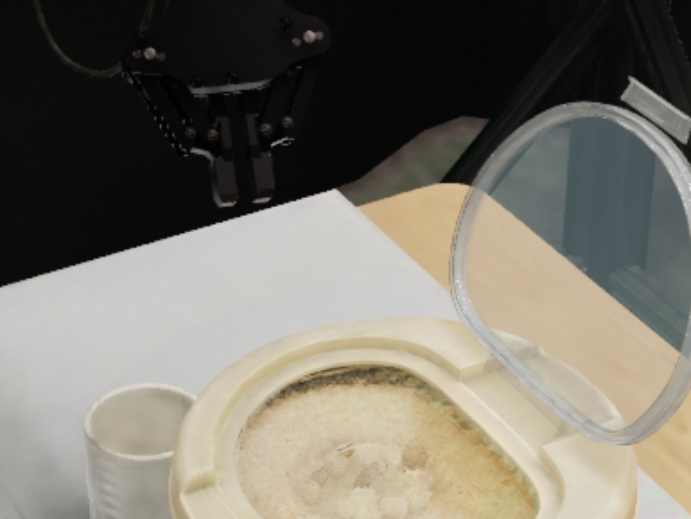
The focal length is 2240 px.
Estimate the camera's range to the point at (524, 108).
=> ~2.30 m.
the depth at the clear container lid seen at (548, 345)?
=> ~0.98 m.
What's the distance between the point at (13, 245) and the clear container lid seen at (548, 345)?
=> ~1.50 m.
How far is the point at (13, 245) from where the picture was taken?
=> ~2.41 m.
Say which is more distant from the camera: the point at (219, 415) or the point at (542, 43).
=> The point at (542, 43).
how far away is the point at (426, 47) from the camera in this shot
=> ~2.66 m.
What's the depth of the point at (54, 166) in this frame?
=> ~2.38 m.
